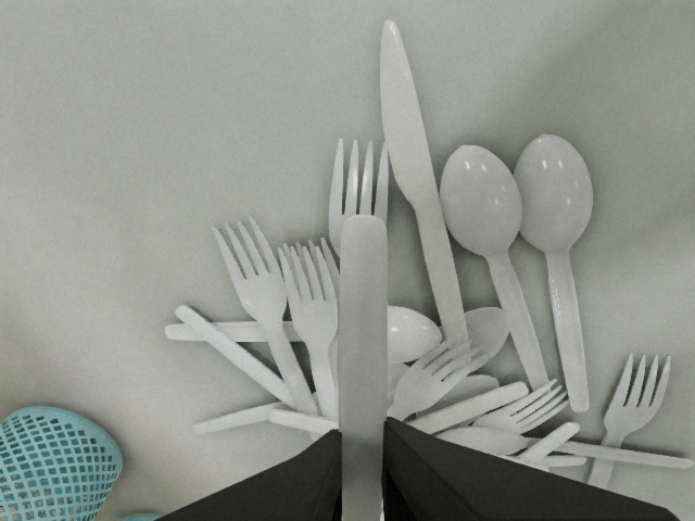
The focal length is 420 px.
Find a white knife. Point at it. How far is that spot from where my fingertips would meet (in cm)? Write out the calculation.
Where the fingertips would meet: at (361, 446), depth ≈ 10.9 cm
White knife: at (437, 241), depth ≈ 19.0 cm
Ahead = object depth − fingertip depth = 19.0 − 10.9 = 8.1 cm
Right of the fingertips ≈ 3.7 cm
Down from the fingertips ≈ -5.7 cm
Total distance = √(ahead² + right² + down²) = √(8.1² + 3.7² + (-5.7)²) = 10.6 cm
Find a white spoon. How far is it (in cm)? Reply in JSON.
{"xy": [564, 205], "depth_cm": 17.7}
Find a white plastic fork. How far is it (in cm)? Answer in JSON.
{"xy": [506, 423], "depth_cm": 23.5}
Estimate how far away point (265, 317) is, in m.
0.216
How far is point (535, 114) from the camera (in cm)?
16.9
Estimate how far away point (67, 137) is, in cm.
18.9
